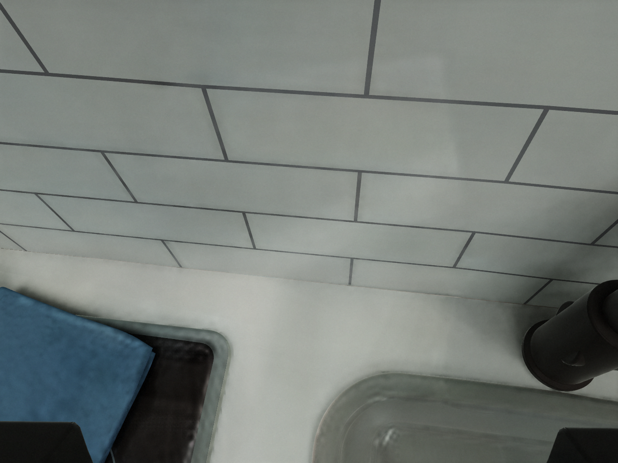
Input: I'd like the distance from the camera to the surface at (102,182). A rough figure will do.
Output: 8 in.
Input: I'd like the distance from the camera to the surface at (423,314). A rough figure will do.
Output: 10 in.
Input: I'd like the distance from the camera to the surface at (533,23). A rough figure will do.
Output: 4 in.
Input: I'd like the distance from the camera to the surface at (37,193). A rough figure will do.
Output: 8 in.
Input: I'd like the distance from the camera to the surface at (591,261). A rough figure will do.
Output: 8 in.
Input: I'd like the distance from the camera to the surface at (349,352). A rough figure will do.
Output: 10 in.
